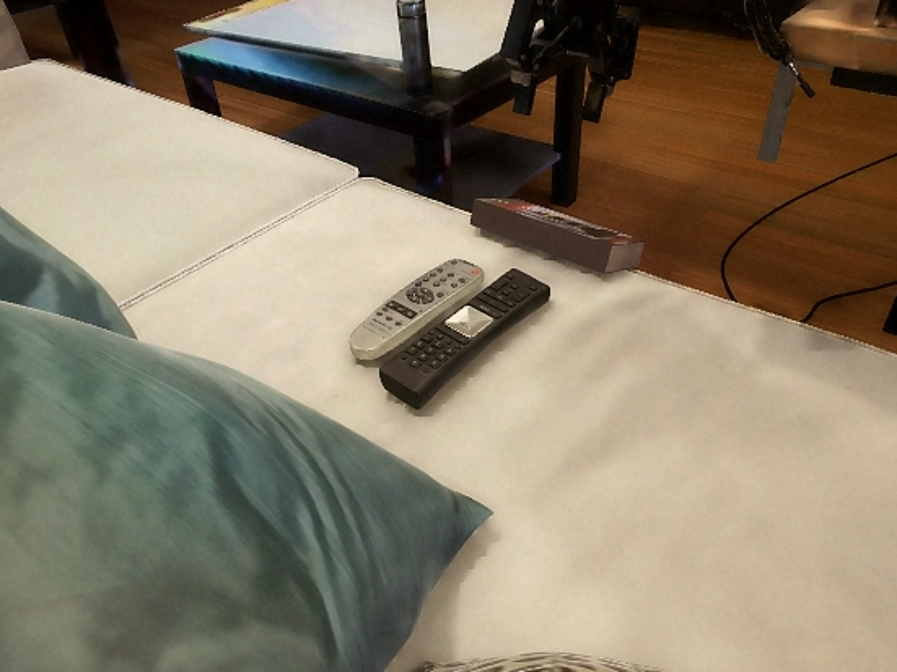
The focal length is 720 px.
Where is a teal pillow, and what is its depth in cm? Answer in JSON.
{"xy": [153, 658], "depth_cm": 24.0}
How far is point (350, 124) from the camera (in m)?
2.018
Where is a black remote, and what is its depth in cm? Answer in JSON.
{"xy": [511, 303], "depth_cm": 65.7}
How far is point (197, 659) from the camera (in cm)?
24.5
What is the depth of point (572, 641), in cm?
44.8
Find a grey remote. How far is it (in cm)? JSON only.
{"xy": [417, 295], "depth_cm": 68.5}
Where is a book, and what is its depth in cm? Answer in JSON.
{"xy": [567, 231], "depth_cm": 74.4}
